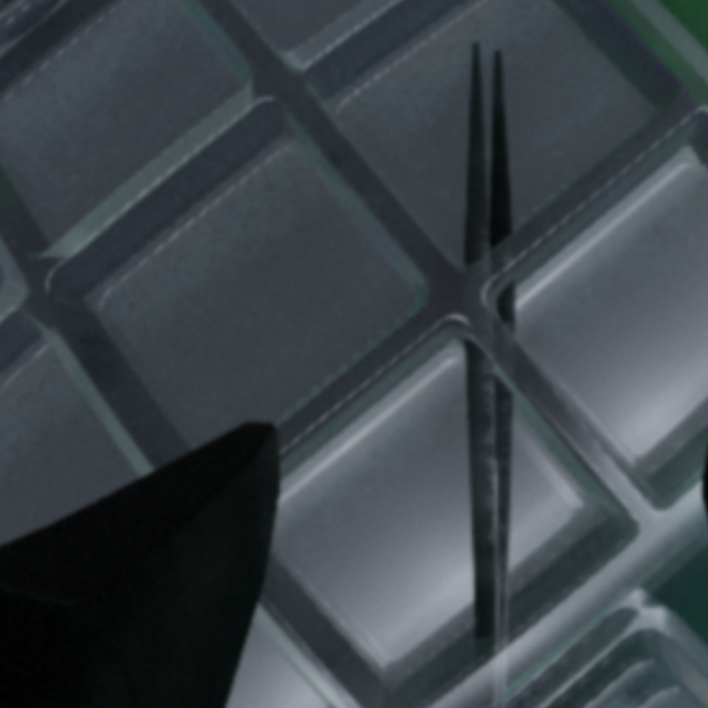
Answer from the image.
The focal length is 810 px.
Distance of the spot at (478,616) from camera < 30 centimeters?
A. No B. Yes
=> B
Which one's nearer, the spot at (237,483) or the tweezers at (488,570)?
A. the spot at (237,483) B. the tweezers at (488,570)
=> A
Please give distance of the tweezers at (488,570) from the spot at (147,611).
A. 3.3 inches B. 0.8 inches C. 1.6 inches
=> A
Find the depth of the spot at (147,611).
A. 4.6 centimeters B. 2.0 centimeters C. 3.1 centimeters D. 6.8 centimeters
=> D
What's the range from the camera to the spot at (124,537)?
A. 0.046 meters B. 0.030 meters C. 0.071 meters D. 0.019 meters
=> C
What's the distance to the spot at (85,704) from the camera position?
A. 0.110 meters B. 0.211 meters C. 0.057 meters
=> C
